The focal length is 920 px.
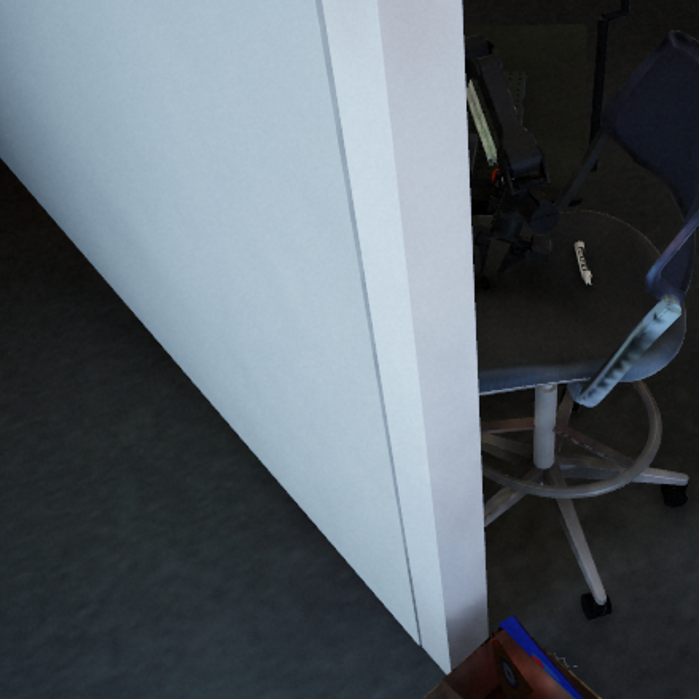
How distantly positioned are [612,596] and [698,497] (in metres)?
0.361

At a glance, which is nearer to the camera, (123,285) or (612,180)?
(123,285)

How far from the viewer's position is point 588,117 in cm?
345.2

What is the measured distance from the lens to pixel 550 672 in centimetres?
175.9

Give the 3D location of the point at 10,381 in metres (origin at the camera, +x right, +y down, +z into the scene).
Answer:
(-1.055, 0.098, 2.871)

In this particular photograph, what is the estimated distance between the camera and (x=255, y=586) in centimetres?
226.8

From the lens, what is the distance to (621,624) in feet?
6.815

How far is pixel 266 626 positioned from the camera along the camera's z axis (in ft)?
7.189

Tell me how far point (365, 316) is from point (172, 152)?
2.003ft

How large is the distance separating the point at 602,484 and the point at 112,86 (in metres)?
1.292

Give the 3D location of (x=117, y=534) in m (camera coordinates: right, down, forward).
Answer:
(-0.610, 0.485, 2.428)

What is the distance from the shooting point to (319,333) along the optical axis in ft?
5.095

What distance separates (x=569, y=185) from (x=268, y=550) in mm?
1163

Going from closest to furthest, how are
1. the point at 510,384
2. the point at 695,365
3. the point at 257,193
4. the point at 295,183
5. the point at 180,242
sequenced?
the point at 295,183 < the point at 257,193 < the point at 510,384 < the point at 180,242 < the point at 695,365

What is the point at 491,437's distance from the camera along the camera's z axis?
231.5 centimetres

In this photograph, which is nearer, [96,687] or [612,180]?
[96,687]

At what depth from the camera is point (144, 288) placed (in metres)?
2.652

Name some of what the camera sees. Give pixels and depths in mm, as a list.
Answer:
- dark grey chair (685, 97): 1581 mm
